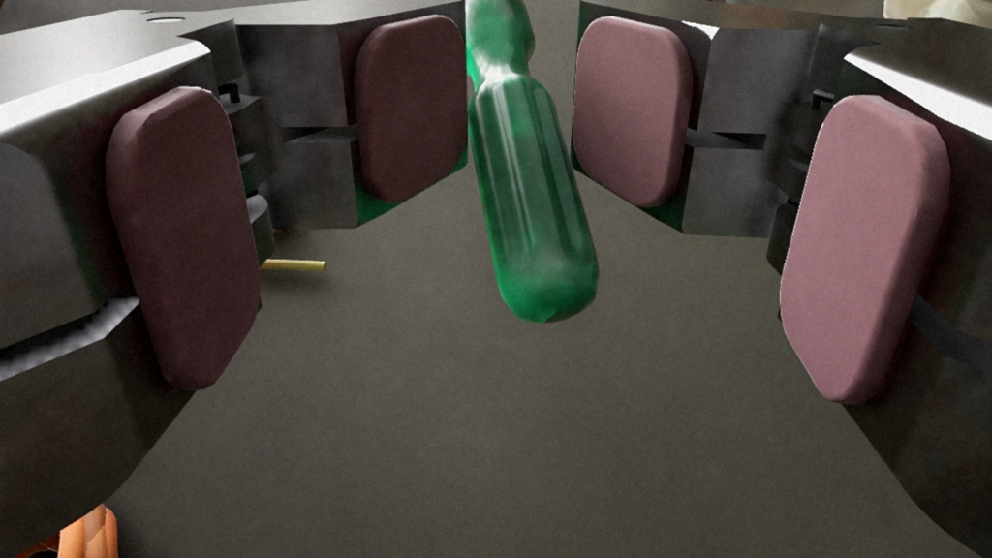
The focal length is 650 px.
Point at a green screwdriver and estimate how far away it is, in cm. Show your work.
Location: (533, 199)
Endpoints: (475, 168), (567, 149)
Apparent span = √((567 − 475)² + (168 − 149)²) = 94 px
True span ≈ 1.9 cm
Distance = focal length × true span ÷ apparent span = 650 × 1.9 ÷ 94 = 13.1 cm
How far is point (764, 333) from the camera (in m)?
0.185
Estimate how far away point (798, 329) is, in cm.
7.6
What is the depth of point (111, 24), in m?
0.084
